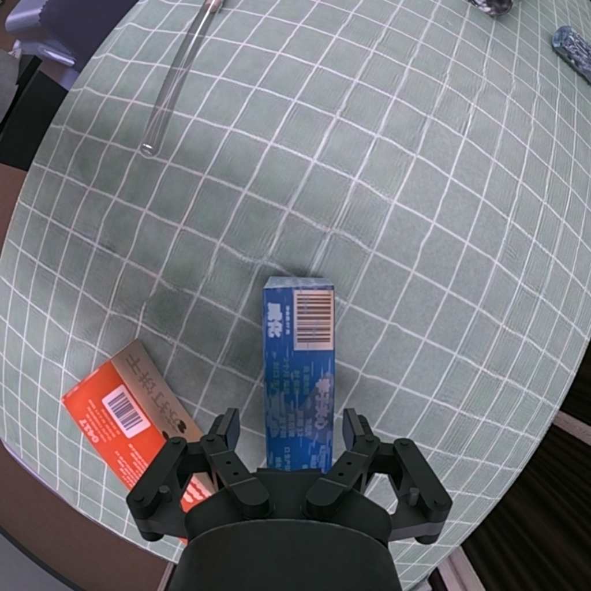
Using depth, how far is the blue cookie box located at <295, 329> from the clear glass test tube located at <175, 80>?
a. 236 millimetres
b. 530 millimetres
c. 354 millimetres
a
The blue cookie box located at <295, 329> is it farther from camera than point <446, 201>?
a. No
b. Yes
a
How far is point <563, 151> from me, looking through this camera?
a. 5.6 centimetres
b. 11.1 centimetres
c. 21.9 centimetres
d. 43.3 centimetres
c
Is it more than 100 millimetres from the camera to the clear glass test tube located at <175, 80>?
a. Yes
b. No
a
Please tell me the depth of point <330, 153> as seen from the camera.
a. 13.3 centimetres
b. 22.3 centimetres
b
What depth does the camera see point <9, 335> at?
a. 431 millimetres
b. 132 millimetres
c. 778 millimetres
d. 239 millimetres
d
